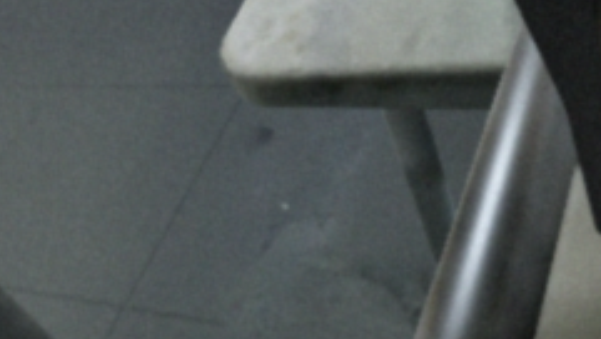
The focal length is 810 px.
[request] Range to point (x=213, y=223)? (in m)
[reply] Roughly 1.56 meters.
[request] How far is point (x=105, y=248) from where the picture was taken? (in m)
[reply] Roughly 1.62 meters.
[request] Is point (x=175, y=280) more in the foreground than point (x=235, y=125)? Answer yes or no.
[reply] Yes.
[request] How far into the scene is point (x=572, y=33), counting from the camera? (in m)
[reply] Roughly 0.16 meters.
